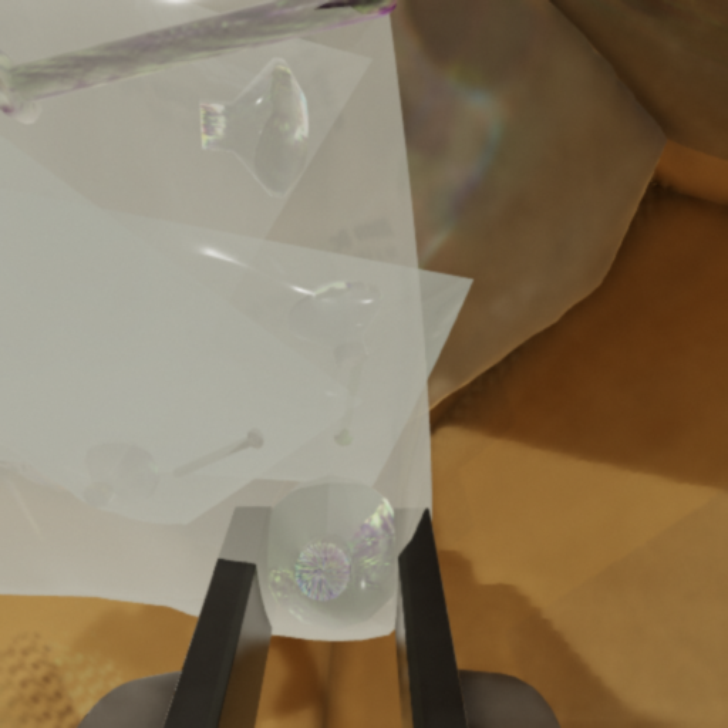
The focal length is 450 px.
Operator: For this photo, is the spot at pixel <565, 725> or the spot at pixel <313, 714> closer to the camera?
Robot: The spot at pixel <565, 725>.
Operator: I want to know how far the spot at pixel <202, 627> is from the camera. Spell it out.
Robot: Sixty-five millimetres.
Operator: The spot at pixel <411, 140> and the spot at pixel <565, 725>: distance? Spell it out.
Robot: One hundred sixty-one millimetres.
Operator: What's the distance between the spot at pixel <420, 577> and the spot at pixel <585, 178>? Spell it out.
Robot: One hundred five millimetres.
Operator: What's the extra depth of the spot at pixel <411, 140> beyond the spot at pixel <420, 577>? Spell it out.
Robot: Thirty-five millimetres.
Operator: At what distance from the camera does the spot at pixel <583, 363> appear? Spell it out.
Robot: One hundred eighty-six millimetres.
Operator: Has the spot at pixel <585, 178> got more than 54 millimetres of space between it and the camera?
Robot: Yes.
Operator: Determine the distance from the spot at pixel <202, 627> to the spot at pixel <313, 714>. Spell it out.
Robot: One hundred eighty-six millimetres.
